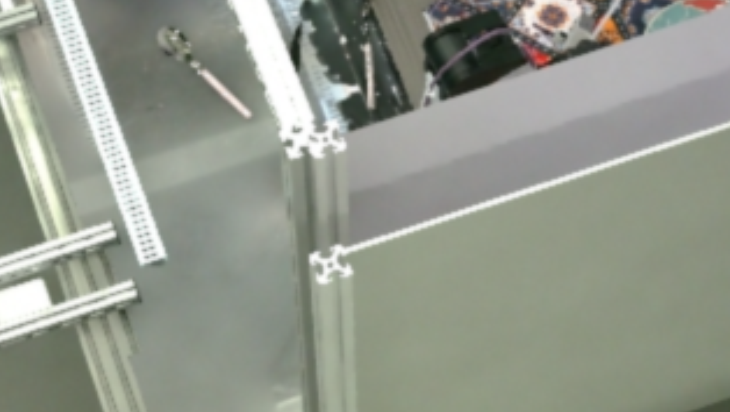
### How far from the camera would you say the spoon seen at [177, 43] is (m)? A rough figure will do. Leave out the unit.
4.1

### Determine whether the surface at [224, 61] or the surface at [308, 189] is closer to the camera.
surface at [308, 189]

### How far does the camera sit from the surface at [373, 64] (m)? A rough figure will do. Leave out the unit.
4.1

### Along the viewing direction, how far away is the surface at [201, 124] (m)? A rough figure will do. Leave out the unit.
4.0

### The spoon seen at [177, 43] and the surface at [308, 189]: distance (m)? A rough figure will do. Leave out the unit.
1.1

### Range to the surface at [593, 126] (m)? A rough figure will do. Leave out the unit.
3.2

